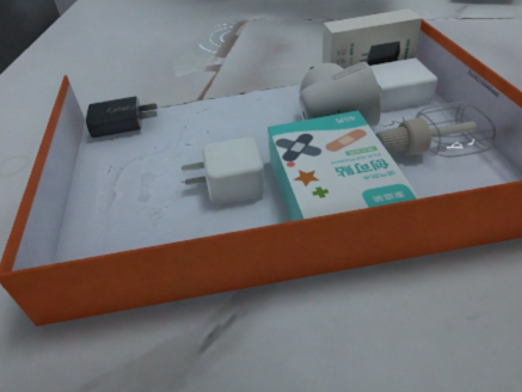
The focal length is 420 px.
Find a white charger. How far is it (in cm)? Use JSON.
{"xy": [231, 165], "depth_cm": 27.6}
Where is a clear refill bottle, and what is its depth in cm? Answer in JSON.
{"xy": [465, 135], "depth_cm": 27.9}
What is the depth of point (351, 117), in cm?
29.4
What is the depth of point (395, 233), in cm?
22.4
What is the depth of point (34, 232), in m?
0.247
